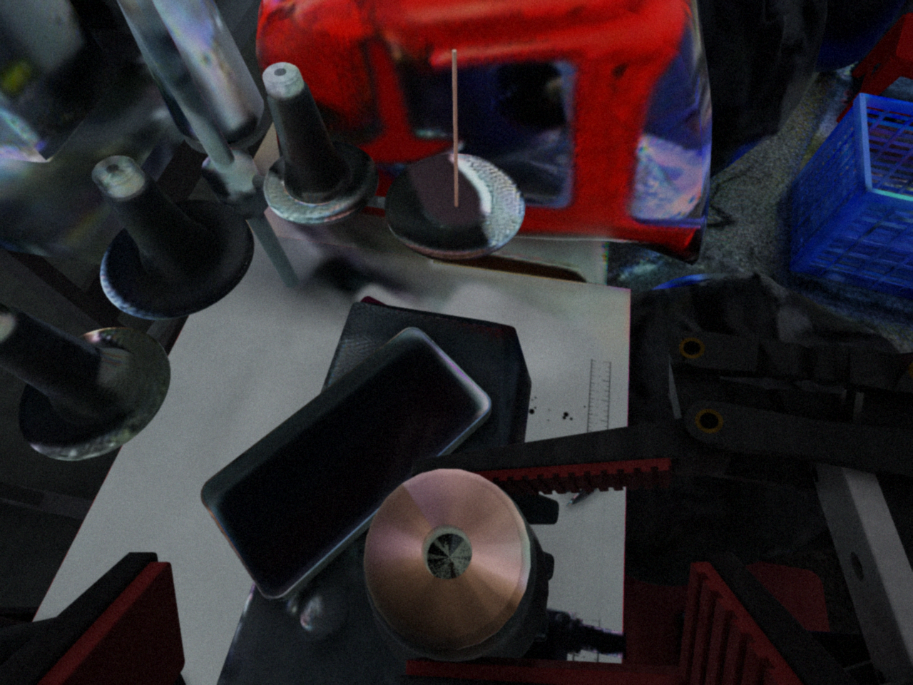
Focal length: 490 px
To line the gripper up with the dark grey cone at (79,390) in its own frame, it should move 27.6 cm left and 5.0 cm down.
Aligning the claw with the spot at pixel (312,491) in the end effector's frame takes 7.7 cm left and 7.7 cm down.
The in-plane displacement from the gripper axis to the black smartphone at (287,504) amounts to 8.9 cm left and 8.3 cm down.
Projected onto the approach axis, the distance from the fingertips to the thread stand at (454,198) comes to 37.1 cm.
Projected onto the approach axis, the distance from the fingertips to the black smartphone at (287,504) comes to 16.1 cm.
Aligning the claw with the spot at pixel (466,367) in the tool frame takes 1.1 cm right and 2.3 cm down.
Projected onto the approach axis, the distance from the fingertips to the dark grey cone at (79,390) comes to 26.4 cm.
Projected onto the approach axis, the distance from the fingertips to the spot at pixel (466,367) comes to 23.0 cm.
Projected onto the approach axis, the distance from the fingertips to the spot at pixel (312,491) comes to 16.5 cm.
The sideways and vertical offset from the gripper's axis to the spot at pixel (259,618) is 9.9 cm left and 13.4 cm down.
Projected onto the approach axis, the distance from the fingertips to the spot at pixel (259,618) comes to 13.5 cm.
